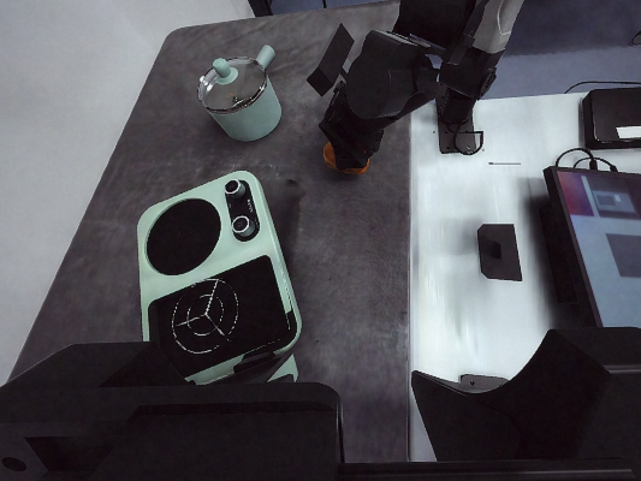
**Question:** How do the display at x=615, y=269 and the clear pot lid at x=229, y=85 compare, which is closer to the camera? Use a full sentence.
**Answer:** In this photo, of the display at x=615, y=269 and the clear pot lid at x=229, y=85, the one closer to the camera is the display.

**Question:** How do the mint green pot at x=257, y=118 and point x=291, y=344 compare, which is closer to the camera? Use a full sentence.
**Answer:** In this photo, of the mint green pot at x=257, y=118 and point x=291, y=344, the one closer to the camera is point x=291, y=344.

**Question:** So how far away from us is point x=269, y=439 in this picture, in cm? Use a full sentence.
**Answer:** The distance between the lens and point x=269, y=439 is 3.0 centimeters.

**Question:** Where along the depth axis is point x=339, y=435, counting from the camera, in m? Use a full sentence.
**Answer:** Measured from the camera, point x=339, y=435 is 0.034 meters away.

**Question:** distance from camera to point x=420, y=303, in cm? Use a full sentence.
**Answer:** Point x=420, y=303 is at a depth of 36.1 centimeters.

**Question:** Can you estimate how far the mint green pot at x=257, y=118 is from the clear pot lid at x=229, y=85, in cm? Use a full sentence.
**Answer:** The real-world distance between the clear pot lid at x=229, y=85 and the mint green pot at x=257, y=118 is approximately 7.5 centimeters.

